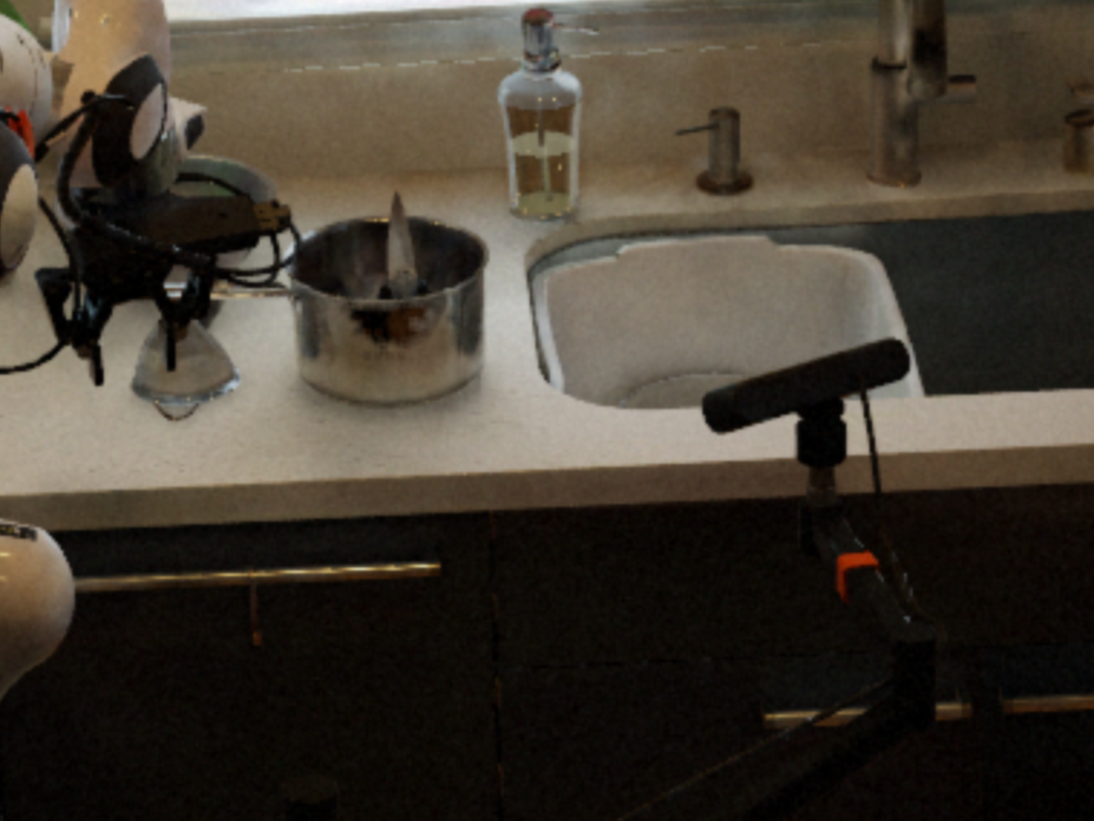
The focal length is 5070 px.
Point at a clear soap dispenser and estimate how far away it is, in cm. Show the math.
Pixel: (545, 128)
Edge pixels: (530, 221), (552, 22)
Apparent size = √((552 - 530)² + (221 - 22)²) = 200 px
True size ≈ 18.6 cm
Depth = focal length × true size / apparent size = 5070 × 18.6 / 200 = 471.5 cm
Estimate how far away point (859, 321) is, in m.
4.528
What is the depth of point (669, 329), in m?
4.555
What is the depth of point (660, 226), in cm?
455.5
